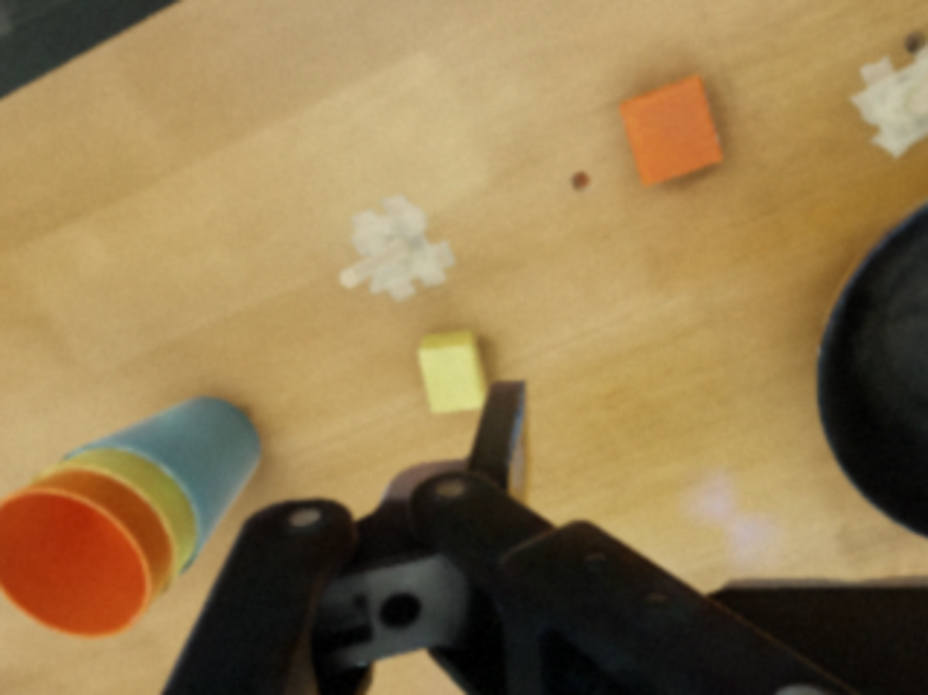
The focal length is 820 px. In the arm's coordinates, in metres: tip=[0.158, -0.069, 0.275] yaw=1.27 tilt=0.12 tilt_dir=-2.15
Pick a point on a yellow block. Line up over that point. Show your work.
Yellow block: pixel (443, 353)
Going straight down, the gripper lands at: (708, 195)
Error right in the picture ~ -0.127 m
Error up in the picture ~ -0.072 m
Picture right, in the arm's axes = (cos(yaw), sin(yaw)) = (cos(1.27), sin(1.27)) = (0.296, 0.955)
Picture up, in the arm's axes = (-sin(yaw), cos(yaw)) = (-0.955, 0.296)
Move = error right * picture right + error up * picture up = -0.127 * (0.296, 0.955) + (-0.072) * (-0.955, 0.296) = (0.031, -0.143) m
Goal = tip + move = (0.158, -0.069) + (0.031, -0.143) = (0.189, -0.212) m
Distance to move = sqrt(0.031**2 + (-0.143)**2) = 0.146 m
Lined up to begin with (within 0.02 m)? 0.146 >= 0.02, so no
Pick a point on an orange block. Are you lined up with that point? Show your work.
Orange block: pixel (658, 143)
Going straight down, the gripper lands at: (708, 195)
Error right in the picture ~ -0.023 m
Error up in the picture ~ 0.026 m
Picture right, in the arm's axes = (cos(yaw), sin(yaw)) = (cos(1.27), sin(1.27)) = (0.296, 0.955)
Picture up, in the arm's axes = (-sin(yaw), cos(yaw)) = (-0.955, 0.296)
Move = error right * picture right + error up * picture up = -0.023 * (0.296, 0.955) + 0.026 * (-0.955, 0.296) = (-0.032, -0.014) m
Goal = tip + move = (0.158, -0.069) + (-0.032, -0.014) = (0.126, -0.083) m
Distance to move = sqrt((-0.032)**2 + (-0.014)**2) = 0.035 m
Lined up (within 0.02 m)? 0.035 >= 0.02, so no
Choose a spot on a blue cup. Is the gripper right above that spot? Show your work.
Blue cup: pixel (216, 469)
Going straight down, the gripper lands at: (708, 195)
Error right in the picture ~ -0.242 m
Error up in the picture ~ -0.125 m
Picture right, in the arm's axes = (cos(yaw), sin(yaw)) = (cos(1.27), sin(1.27)) = (0.296, 0.955)
Picture up, in the arm's axes = (-sin(yaw), cos(yaw)) = (-0.955, 0.296)
Move = error right * picture right + error up * picture up = -0.242 * (0.296, 0.955) + (-0.125) * (-0.955, 0.296) = (0.048, -0.268) m
Goal = tip + move = (0.158, -0.069) + (0.048, -0.268) = (0.206, -0.337) m
Distance to move = sqrt(0.048**2 + (-0.268)**2) = 0.272 m
Lined up (within 0.02 m)? 0.272 >= 0.02, so no
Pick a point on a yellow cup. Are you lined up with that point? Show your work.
Yellow cup: pixel (170, 510)
Going straight down, the gripper lands at: (708, 195)
Error right in the picture ~ -0.239 m
Error up in the picture ~ -0.122 m
Picture right, in the arm's axes = (cos(yaw), sin(yaw)) = (cos(1.27), sin(1.27)) = (0.296, 0.955)
Picture up, in the arm's axes = (-sin(yaw), cos(yaw)) = (-0.955, 0.296)
Move = error right * picture right + error up * picture up = -0.239 * (0.296, 0.955) + (-0.122) * (-0.955, 0.296) = (0.046, -0.264) m
Goal = tip + move = (0.158, -0.069) + (0.046, -0.264) = (0.204, -0.333) m
Distance to move = sqrt(0.046**2 + (-0.264)**2) = 0.268 m
Lined up (within 0.02 m)? 0.268 >= 0.02, so no
